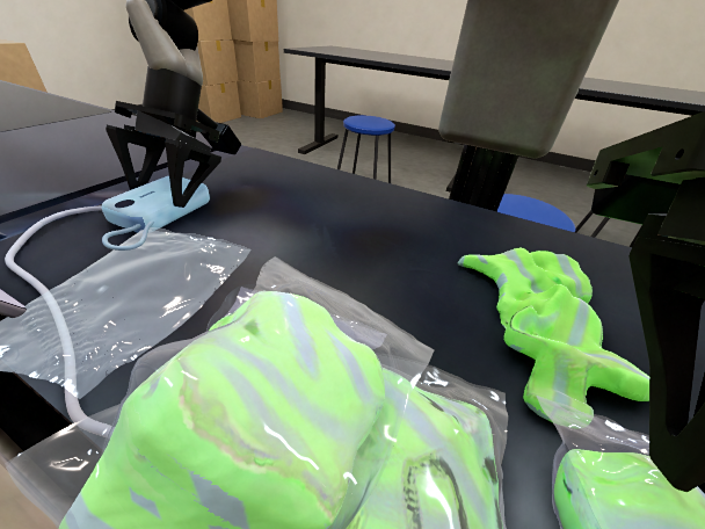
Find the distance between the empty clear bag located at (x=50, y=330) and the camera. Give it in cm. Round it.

24

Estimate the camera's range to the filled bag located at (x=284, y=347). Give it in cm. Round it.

15

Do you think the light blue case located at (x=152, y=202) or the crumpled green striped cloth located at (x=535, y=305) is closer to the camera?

crumpled green striped cloth

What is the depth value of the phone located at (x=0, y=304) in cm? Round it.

24

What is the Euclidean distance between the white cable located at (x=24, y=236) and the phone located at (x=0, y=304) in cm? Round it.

14

